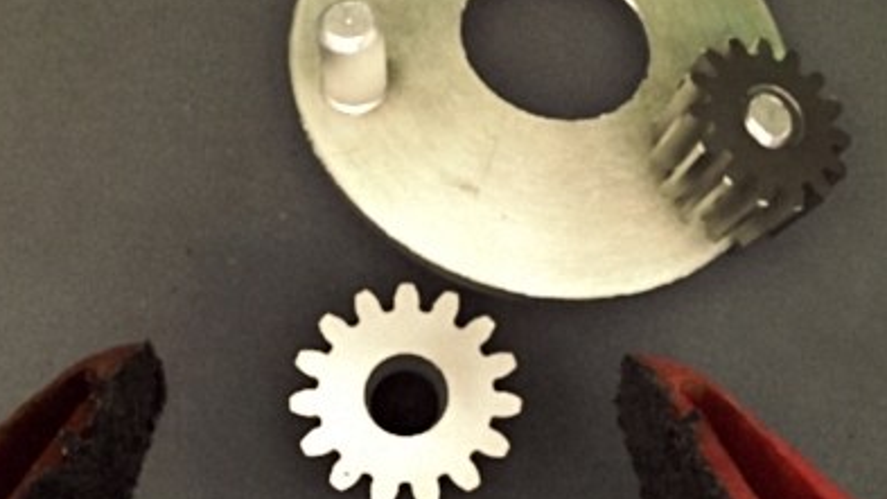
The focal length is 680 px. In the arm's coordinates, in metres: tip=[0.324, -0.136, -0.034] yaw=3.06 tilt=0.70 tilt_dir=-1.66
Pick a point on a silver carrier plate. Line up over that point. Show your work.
Silver carrier plate: at (441, 172)
Spot straight below the gripper: (396, 419)
Gap right in the picture ≈ 0.010 m
Gap up in the picture ≈ 0.054 m
Picture right, in the arm's axes = (cos(yaw), sin(yaw)) = (cos(3.06), sin(3.06)) = (-0.997, 0.082)
Picture up, in the arm's axes = (-sin(yaw), cos(yaw)) = (-0.082, -0.997)
Move = gap right × picture right + gap up × picture up = 0.010 × (-0.997, 0.082) + 0.054 × (-0.082, -0.997) = (-0.014, -0.053) m
Target = tip + move = (0.324, -0.136) + (-0.014, -0.053) = (0.310, -0.189) m
Length of the move = √((-0.014)² + (-0.053)²) = 0.055 m
Lined up before the move (within 0.02 m)? 0.055 ≥ 0.02, so no
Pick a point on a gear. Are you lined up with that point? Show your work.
Gear: at (757, 184)
Spot straight below the gripper: (396, 419)
Gap right in the picture ≈ 0.072 m
Gap up in the picture ≈ 0.040 m
Picture right, in the arm's axes = (cos(yaw), sin(yaw)) = (cos(3.06), sin(3.06)) = (-0.997, 0.082)
Picture up, in the arm's axes = (-sin(yaw), cos(yaw)) = (-0.082, -0.997)
Move = gap right × picture right + gap up × picture up = 0.072 × (-0.997, 0.082) + 0.040 × (-0.082, -0.997) = (-0.075, -0.034) m
Target = tip + move = (0.324, -0.136) + (-0.075, -0.034) = (0.249, -0.170) m
Length of the move = √((-0.075)² + (-0.034)²) = 0.082 m
Lined up (within 0.02 m)? 0.082 ≥ 0.02, so no
